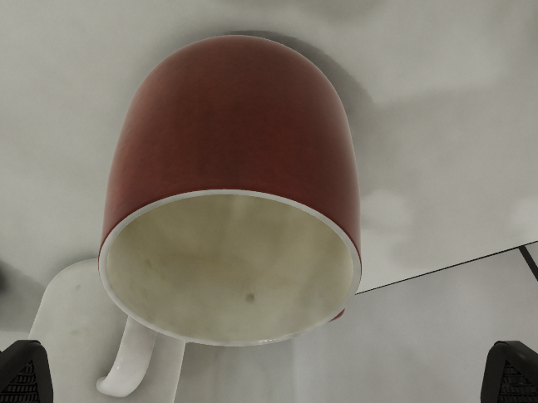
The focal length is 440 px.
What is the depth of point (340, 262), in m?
0.152
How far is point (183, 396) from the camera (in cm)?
30.5
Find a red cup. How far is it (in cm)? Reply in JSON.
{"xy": [186, 194], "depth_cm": 10.8}
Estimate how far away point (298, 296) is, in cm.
16.3
